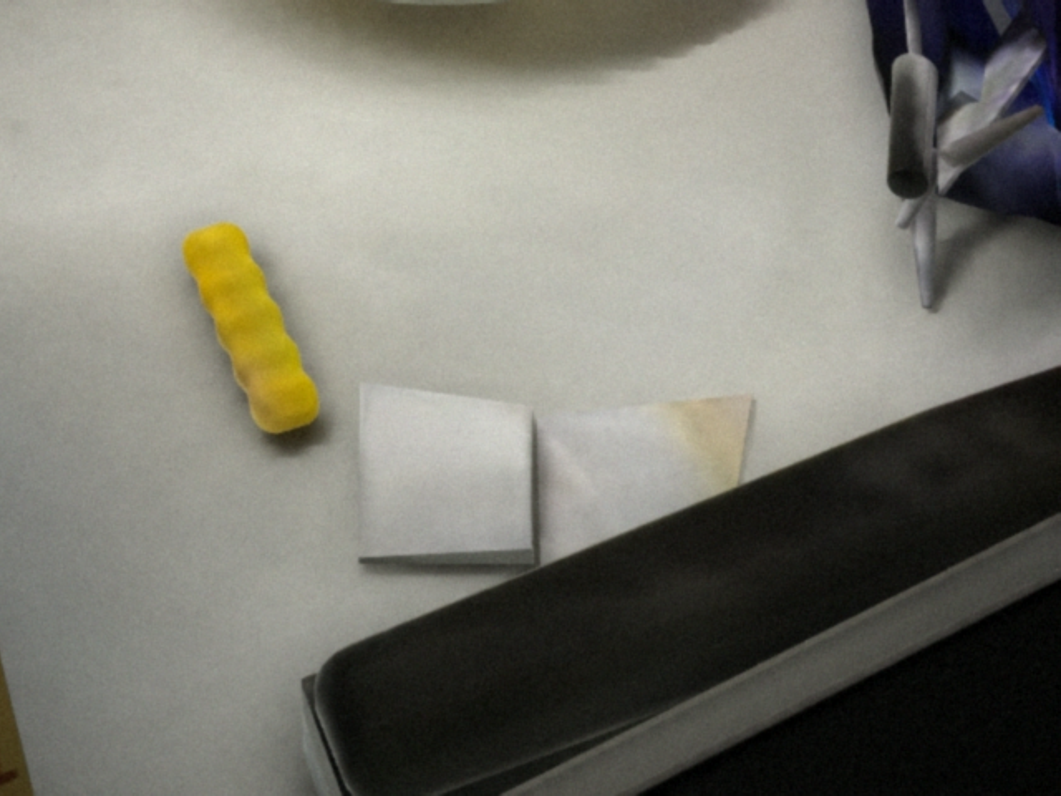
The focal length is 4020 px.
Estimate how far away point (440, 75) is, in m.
0.834
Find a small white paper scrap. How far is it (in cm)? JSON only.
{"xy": [448, 486], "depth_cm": 75.9}
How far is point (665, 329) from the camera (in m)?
0.786
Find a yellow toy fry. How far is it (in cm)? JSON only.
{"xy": [242, 337], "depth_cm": 78.0}
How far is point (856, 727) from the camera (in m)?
0.618
